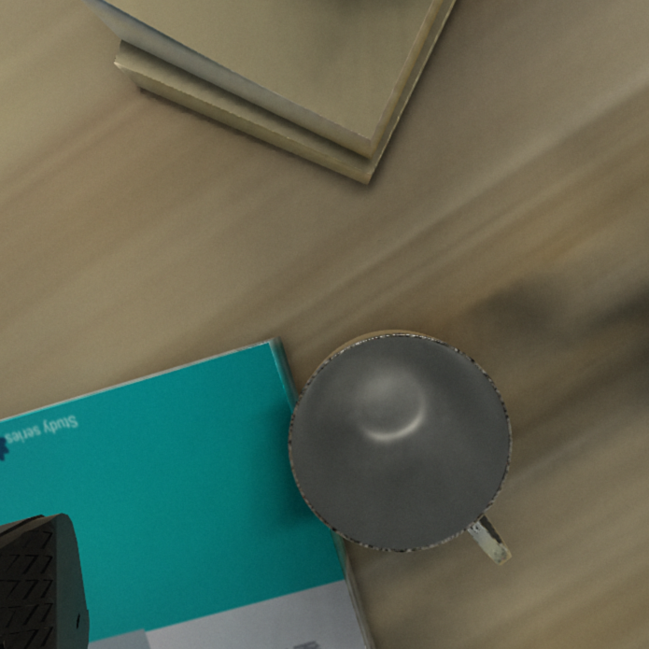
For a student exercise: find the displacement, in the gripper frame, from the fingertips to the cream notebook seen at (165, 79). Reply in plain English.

9.8 centimetres to the left, 16.8 centimetres up and 7.7 centimetres forward, relative to the hand.

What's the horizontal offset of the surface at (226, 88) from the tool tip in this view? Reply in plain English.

6.9 centimetres to the left or so.

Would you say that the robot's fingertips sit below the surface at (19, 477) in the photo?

Yes.

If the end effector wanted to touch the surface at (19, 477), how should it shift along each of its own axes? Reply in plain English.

The hand-frame displacement from the fingertips to the surface at (19, 477) is 17.3 centimetres to the left, 2.0 centimetres down and 8.4 centimetres forward.

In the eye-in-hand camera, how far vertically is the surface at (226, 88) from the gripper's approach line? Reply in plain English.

I'd say 16.2 centimetres up.

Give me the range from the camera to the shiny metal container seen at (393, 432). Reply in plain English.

Its depth is about 16.4 centimetres.

